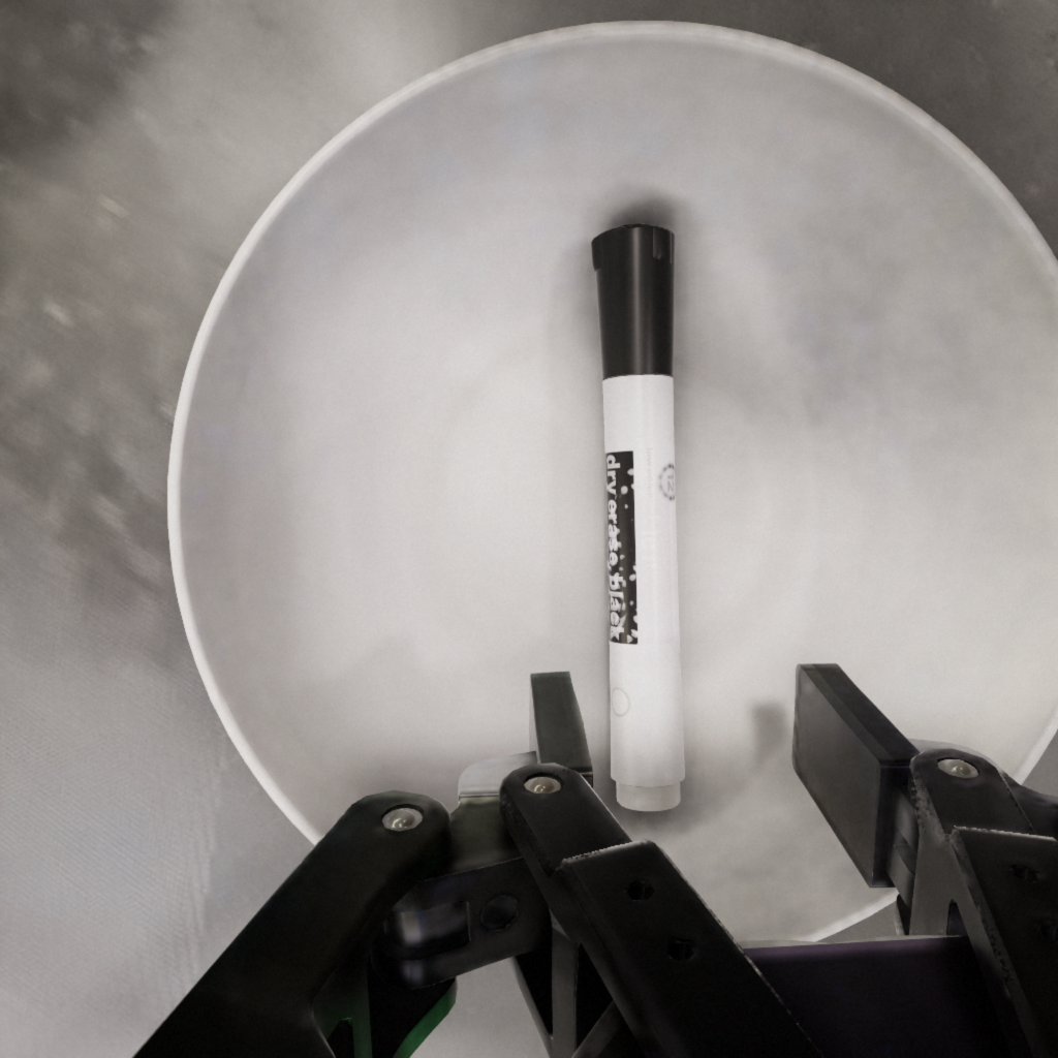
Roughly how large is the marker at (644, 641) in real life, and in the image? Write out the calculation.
True size ~ 9.5 cm
Edge pixels: (639, 375), (648, 811)
Size in the image = sqrt((648 - 639)**2 + (811 - 375)**2) = 436 px
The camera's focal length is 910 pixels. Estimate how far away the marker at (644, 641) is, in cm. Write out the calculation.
Distance = focal length * true size / size in the image = 910 * 9.5 / 436 = 19.8 cm
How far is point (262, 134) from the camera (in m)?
0.22
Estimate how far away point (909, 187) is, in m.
0.17
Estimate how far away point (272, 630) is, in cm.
18.6
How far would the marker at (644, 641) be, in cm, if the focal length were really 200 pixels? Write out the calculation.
Distance = focal length * true size / size in the image = 200 * 9.5 / 436 = 4.4 cm
